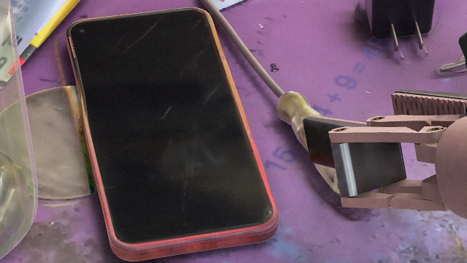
The black smartphone is roughly 7.9 cm across.
The distance between the camera and the black smartphone comes out to 79.2 cm.
